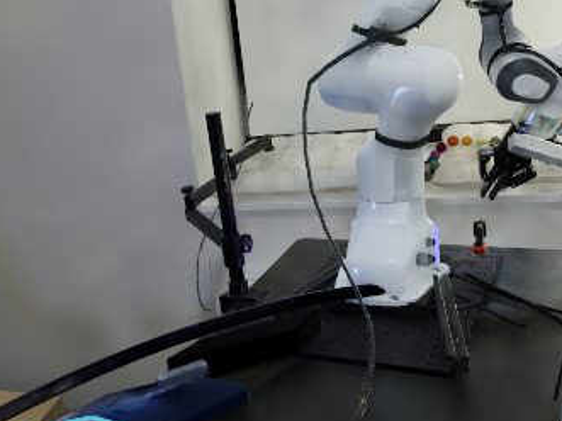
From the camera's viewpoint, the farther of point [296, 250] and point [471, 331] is point [296, 250].
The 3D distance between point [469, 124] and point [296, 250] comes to 82.8 centimetres.
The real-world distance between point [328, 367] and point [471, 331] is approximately 23.1 centimetres.
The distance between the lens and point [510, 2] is 155.9 centimetres.
